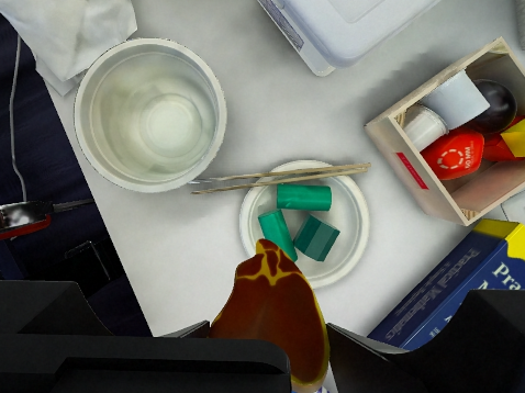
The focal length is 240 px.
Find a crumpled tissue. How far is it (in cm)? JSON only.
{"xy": [95, 17], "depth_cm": 27.2}
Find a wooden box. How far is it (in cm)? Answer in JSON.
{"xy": [466, 191], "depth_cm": 27.6}
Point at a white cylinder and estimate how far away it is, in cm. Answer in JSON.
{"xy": [456, 90], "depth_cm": 22.7}
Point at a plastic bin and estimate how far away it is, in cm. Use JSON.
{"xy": [316, 57], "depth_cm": 24.0}
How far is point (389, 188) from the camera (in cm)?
29.6
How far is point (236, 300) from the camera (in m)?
0.15
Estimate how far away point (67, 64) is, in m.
0.27
